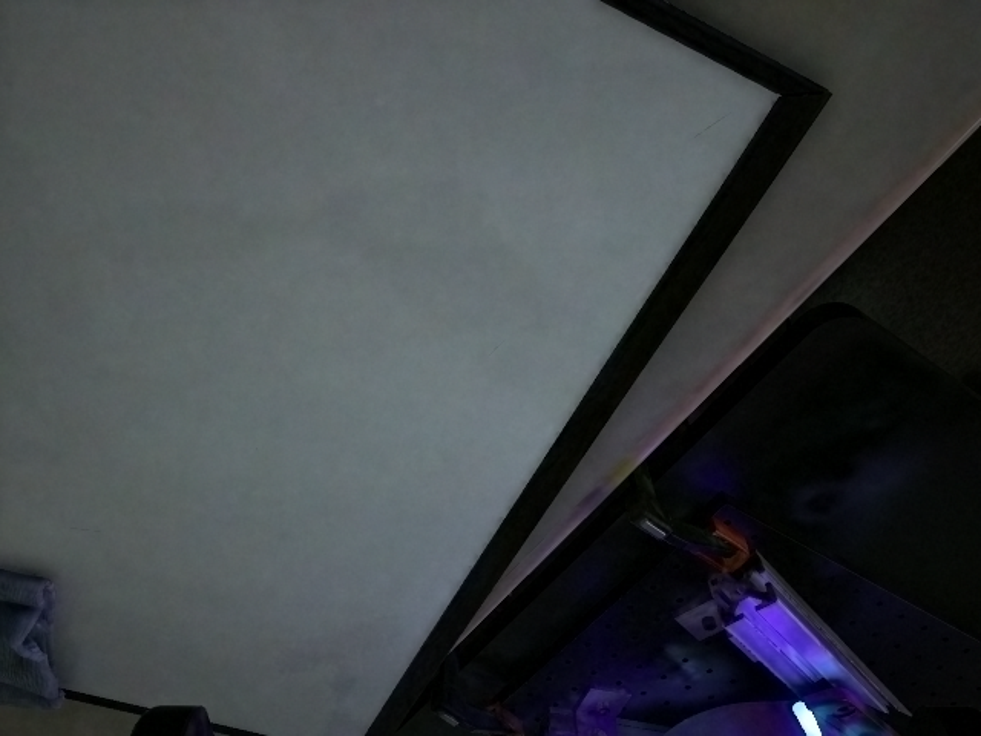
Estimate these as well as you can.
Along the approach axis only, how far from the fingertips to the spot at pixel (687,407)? The spot at pixel (687,407) lies ahead of the gripper tips, along the gripper axis, by 282 mm.
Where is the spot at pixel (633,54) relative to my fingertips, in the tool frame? The fingertips will meet the spot at pixel (633,54) after a gripper-frame move of 52 mm right, 45 mm up and 262 mm forward.
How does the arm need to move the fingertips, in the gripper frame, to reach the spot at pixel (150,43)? The fingertips will meet the spot at pixel (150,43) after a gripper-frame move of 148 mm left, 50 mm up and 258 mm forward.
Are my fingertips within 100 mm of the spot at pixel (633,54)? No
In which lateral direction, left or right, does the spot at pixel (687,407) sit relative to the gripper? The spot at pixel (687,407) is positioned to the gripper's right.
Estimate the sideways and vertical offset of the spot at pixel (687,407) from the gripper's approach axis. In the gripper's frame, pointing the fingers straight at the spot at pixel (687,407) calls for a shift of 105 mm right and 146 mm down.
